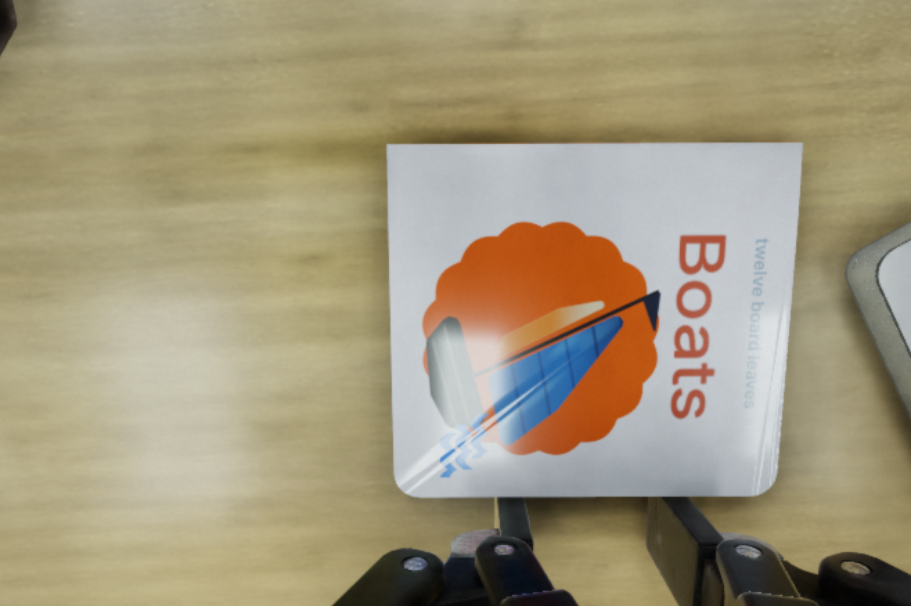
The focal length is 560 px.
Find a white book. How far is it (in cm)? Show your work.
Location: (584, 361)
Edges: (390, 320), (790, 319)
Size in the image = sqrt((790 - 390)^2 + (320 - 319)^2) = 400 px
True size: about 10.0 cm
Distance from the camera = focal length * true size / size in the image = 560 * 10.0 / 400 = 14.0 cm
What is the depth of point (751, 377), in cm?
14.2
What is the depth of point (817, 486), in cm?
16.4
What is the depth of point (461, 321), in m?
0.140
